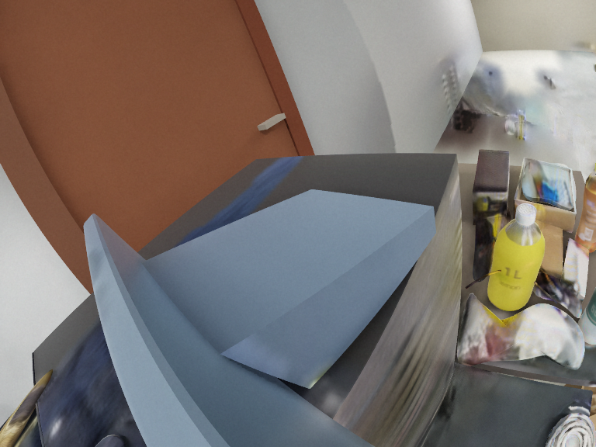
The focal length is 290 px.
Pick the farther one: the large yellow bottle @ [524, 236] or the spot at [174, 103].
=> spot at [174, 103]
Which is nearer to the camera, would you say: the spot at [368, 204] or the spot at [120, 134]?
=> spot at [368, 204]
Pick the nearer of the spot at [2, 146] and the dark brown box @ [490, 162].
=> spot at [2, 146]
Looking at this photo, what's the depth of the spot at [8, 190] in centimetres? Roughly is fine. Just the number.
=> 45
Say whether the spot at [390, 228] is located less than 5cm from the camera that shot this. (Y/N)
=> N
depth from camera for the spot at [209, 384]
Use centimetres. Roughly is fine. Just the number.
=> 3
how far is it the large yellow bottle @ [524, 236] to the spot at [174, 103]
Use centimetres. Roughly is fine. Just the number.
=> 90
